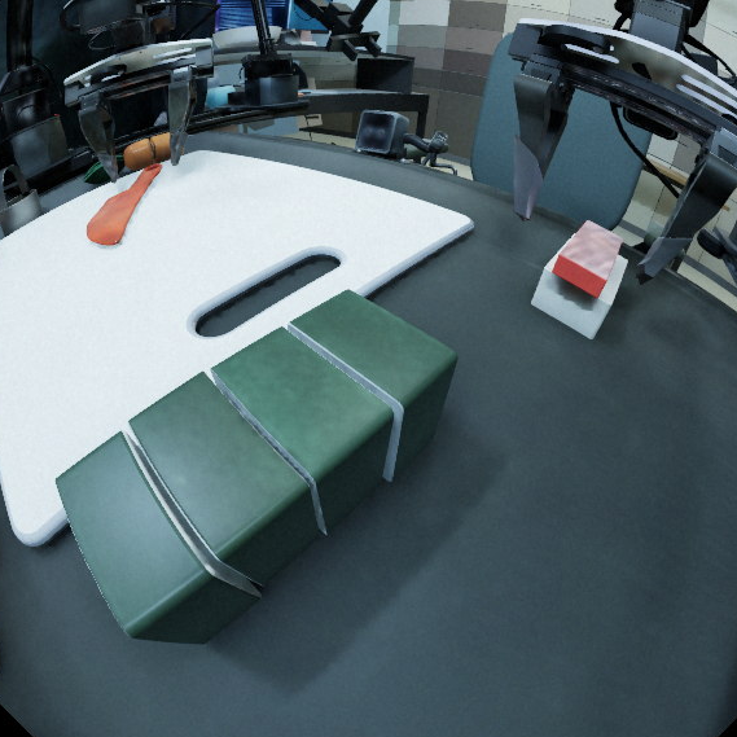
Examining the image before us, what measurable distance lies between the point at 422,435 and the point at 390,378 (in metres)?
0.027

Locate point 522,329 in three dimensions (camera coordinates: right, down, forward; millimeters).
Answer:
(68, -17, 146)

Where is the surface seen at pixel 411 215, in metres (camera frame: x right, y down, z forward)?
(0.026, -0.095, 0.206)

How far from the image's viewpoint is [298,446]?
6.2 cm

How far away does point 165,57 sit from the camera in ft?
0.650

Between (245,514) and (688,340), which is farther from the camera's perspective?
(688,340)

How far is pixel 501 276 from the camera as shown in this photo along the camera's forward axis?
175mm

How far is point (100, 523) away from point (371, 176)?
12.19 inches

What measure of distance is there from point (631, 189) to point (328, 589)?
0.919 meters

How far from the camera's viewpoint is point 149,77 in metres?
0.198

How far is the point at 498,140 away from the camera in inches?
28.44

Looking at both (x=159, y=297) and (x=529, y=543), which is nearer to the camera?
(x=529, y=543)

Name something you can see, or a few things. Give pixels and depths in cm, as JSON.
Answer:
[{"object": "metal cylinder", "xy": [8, 211], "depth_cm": 20.3}, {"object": "toy salmon slice", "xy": [588, 262], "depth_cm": 12.9}, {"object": "toy knife", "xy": [102, 229], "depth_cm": 18.3}, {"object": "green block", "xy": [237, 505], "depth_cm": 5.3}]

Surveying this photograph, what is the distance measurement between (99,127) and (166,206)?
0.128 metres

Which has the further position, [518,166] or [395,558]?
[518,166]

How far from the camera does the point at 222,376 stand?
0.238 feet

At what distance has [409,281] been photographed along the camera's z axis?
16.5 centimetres

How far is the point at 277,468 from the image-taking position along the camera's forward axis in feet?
0.193
